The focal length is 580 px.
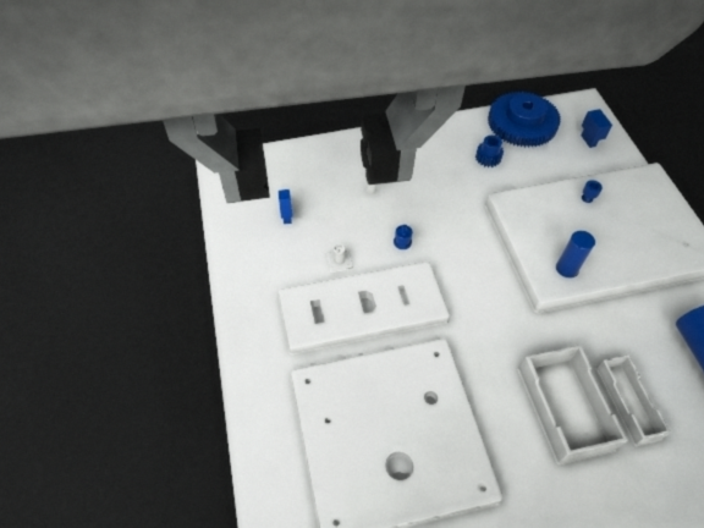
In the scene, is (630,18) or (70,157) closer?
(630,18)

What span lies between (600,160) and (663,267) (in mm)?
121

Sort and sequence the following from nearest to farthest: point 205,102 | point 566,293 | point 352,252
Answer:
point 205,102
point 566,293
point 352,252

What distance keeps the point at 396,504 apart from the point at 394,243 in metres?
0.196

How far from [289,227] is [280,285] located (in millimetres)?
55

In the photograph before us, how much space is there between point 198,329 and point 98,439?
99 mm

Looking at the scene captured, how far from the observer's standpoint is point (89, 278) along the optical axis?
45.3cm

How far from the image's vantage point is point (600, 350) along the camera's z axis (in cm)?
41.6

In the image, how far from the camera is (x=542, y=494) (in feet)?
1.188

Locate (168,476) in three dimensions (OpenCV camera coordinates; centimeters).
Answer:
(-11.8, 13.6, 37.1)

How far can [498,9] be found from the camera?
0.137 m

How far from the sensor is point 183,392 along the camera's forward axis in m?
0.402

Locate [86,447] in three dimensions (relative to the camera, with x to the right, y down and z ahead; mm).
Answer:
(-176, 121, 380)

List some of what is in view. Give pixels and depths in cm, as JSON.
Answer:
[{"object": "blue peg", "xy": [579, 238], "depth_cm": 40.9}, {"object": "large blue toothed disc", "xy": [524, 116], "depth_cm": 51.7}]

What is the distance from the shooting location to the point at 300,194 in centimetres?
49.3

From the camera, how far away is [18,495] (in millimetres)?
363

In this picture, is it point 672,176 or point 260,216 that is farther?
point 672,176

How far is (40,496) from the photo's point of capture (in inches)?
14.29
